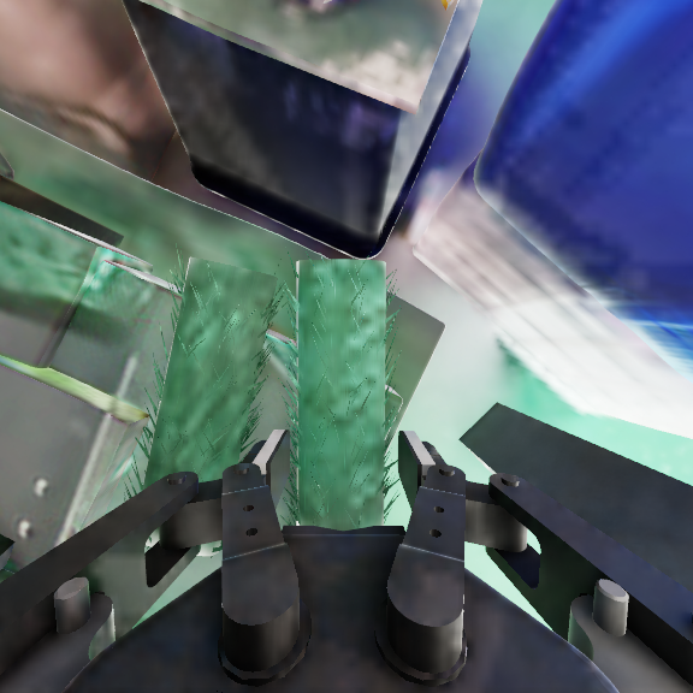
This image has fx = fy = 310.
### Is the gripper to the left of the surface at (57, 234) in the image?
No

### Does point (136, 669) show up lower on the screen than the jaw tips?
Yes

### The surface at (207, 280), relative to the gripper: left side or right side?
Left

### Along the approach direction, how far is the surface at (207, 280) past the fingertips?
~9 mm

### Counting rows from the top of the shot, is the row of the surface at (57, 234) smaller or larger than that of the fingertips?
Smaller

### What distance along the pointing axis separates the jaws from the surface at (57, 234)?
~7 mm

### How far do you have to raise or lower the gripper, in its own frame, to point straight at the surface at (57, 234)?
Up by 101 mm

